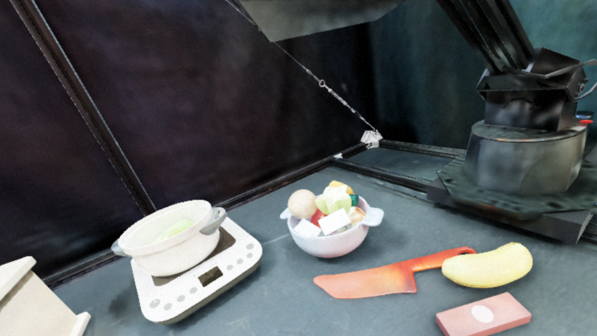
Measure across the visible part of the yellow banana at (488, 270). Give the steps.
Real size ~ 3.3 cm
Edges: (484, 253), (492, 286)
Apparent size = sqrt((492 - 484)**2 + (286 - 253)**2) = 34 px
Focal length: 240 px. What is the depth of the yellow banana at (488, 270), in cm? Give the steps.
Distance = focal length * real size / apparent size = 240 * 3.3 / 34 = 23.3 cm
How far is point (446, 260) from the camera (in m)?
0.275
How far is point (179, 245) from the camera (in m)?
0.309
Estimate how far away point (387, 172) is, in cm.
54.0
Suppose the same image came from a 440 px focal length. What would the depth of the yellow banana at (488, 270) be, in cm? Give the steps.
Distance = focal length * real size / apparent size = 440 * 3.3 / 34 = 42.7 cm
